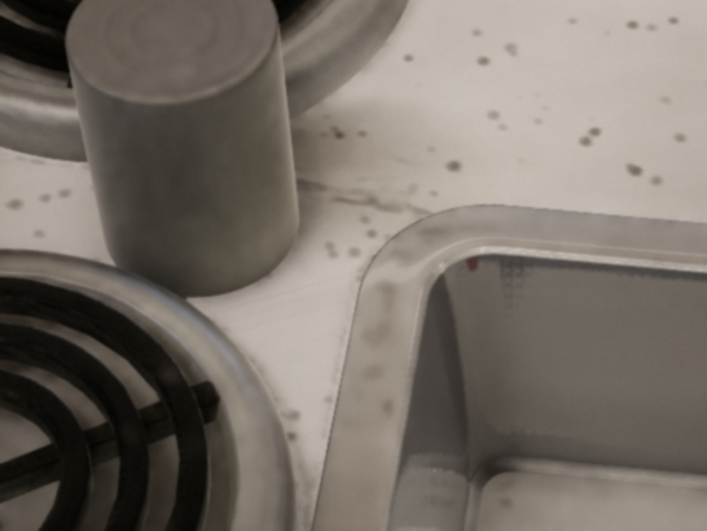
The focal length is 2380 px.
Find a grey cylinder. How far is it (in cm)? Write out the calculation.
Pixel: (194, 44)
Endpoints: (84, 141), (288, 115)
Size in the image = √((288 − 84)² + (141 − 115)²) = 206 px
Physical size ≈ 4.2 cm
Distance from the camera = focal length × physical size / size in the image = 2380 × 4.2 / 206 = 48.5 cm
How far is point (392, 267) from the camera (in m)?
0.52
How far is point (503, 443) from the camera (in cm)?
55.7
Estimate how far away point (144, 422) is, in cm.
47.6
